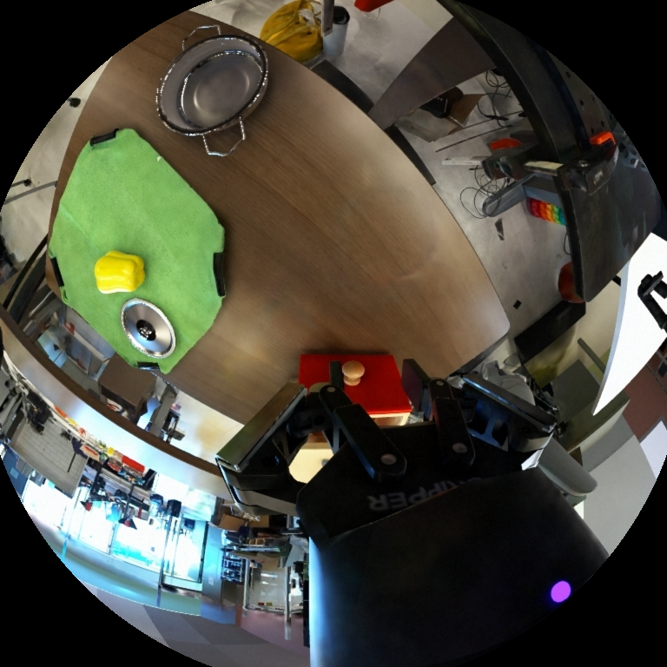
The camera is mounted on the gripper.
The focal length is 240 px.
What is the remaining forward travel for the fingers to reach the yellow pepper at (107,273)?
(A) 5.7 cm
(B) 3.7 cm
B
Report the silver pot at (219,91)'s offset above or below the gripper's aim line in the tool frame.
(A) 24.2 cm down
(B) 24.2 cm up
B
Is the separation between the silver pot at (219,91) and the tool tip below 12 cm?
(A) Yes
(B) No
B
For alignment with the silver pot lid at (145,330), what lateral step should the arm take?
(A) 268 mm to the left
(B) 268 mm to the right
A
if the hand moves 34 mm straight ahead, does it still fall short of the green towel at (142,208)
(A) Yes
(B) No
A
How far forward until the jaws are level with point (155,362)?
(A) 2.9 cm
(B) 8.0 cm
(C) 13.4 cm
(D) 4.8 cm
C
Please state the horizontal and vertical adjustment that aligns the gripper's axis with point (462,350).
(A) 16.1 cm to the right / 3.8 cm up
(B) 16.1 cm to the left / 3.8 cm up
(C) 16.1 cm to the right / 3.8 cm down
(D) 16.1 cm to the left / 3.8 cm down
C
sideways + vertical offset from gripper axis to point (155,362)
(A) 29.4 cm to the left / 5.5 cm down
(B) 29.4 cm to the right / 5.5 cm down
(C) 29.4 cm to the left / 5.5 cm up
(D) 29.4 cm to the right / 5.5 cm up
A
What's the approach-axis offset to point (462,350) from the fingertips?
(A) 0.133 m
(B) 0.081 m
A
